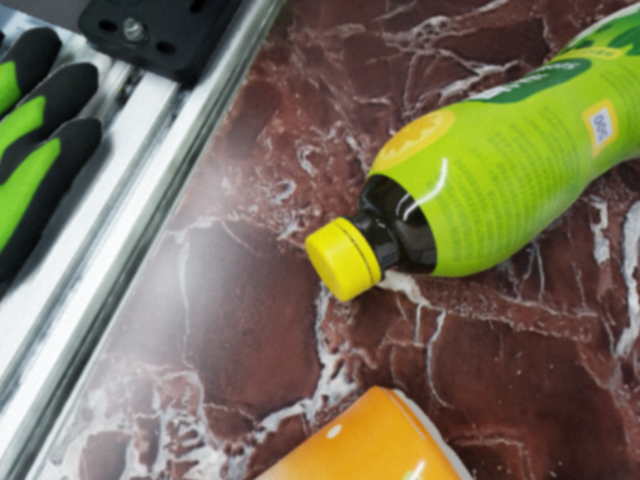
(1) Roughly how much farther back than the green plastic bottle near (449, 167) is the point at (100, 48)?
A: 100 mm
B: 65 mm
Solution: B
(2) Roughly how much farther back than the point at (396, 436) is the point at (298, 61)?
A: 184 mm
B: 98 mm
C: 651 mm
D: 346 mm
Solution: B
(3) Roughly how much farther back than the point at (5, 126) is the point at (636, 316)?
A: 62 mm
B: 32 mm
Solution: B
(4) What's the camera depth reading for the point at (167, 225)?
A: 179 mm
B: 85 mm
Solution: A
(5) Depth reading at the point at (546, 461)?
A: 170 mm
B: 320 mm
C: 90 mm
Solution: A
